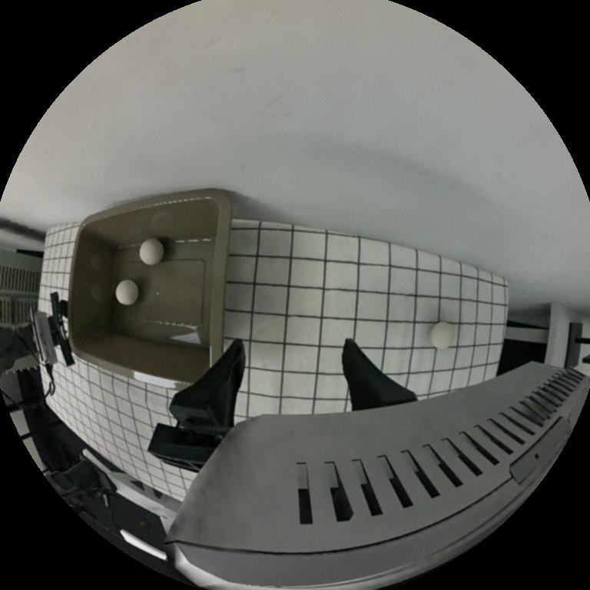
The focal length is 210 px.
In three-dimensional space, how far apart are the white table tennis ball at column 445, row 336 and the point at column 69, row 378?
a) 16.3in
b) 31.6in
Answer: b)
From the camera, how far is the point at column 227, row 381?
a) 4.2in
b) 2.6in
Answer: a)
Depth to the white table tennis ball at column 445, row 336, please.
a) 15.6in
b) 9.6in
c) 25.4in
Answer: b)
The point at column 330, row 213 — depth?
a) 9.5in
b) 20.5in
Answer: a)
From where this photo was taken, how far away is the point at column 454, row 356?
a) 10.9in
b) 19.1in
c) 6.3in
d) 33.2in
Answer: a)
